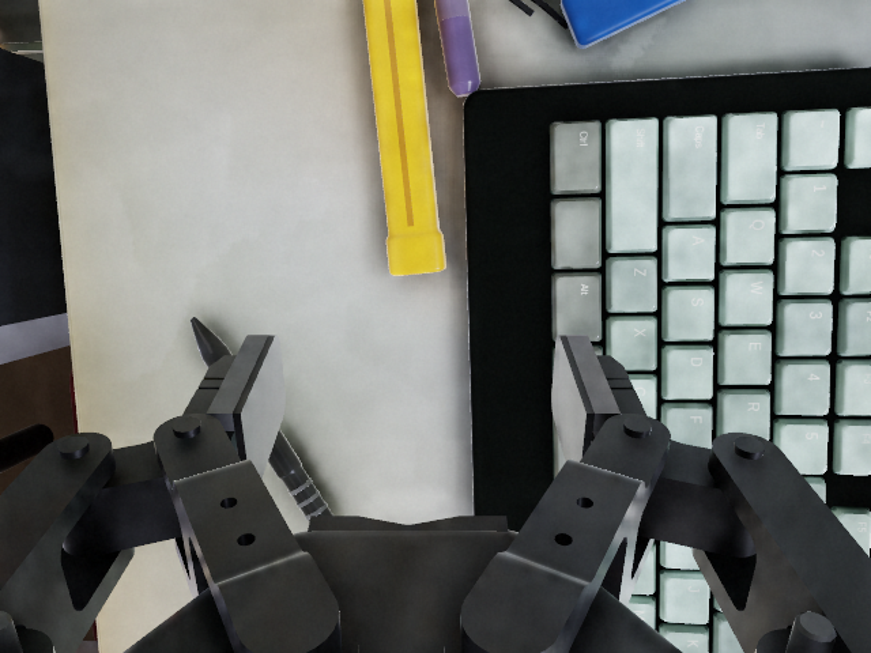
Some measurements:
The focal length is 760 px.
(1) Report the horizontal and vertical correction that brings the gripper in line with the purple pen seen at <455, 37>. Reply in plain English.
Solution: Translate 10 mm to the right and 68 mm up.
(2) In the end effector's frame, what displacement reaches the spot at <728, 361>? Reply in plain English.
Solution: In the end effector's frame, the offset from the fingertips to the spot at <728, 361> is 92 mm to the right, 19 mm down and 38 mm forward.
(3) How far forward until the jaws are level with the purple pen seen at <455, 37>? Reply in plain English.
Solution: Approximately 82 mm.
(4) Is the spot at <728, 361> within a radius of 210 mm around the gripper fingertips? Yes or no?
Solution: Yes
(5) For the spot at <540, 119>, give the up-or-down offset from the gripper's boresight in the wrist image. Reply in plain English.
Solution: The spot at <540, 119> is 46 mm up.
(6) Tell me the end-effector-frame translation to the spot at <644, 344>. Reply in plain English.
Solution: Measured from the fingertips in the end effector's frame, the spot at <644, 344> lies 67 mm to the right, 16 mm down and 43 mm forward.
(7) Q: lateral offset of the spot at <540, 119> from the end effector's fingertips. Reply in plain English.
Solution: 36 mm to the right to line up with the spot at <540, 119>.
